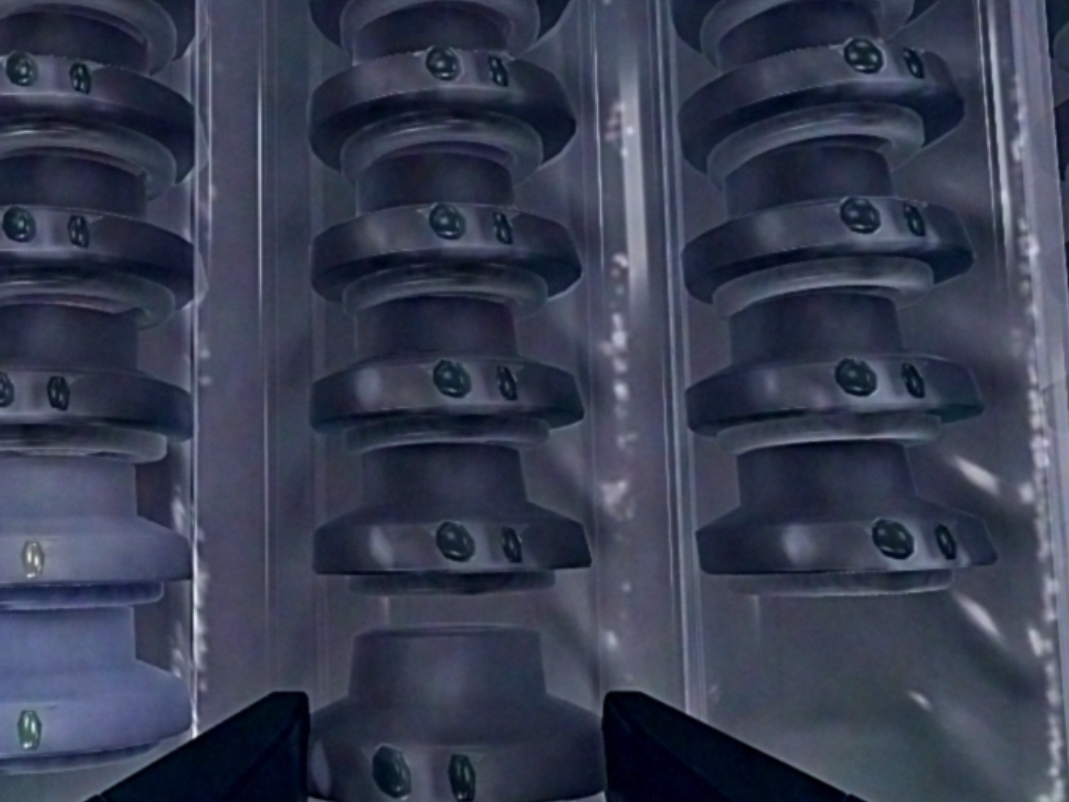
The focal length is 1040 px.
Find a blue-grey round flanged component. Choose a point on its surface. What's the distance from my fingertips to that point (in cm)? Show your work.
Where the fingertips would meet: pixel (467, 720), depth ~ 11.8 cm
Blue-grey round flanged component: pixel (46, 538), depth ~ 13.0 cm
Forward = object depth - fingertip depth = 13.0 - 11.8 = 1.2 cm
Right of the fingertips ~ -5.2 cm
Down from the fingertips ~ -2.0 cm
Distance = sqrt(forward**2 + right**2 + down**2) = sqrt(1.2**2 + (-5.2)**2 + (-2.0)**2) = 5.7 cm
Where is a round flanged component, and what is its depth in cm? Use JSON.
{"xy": [427, 757], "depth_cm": 10.8}
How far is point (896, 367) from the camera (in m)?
0.13
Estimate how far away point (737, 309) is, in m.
0.15
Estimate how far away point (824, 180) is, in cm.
14.1
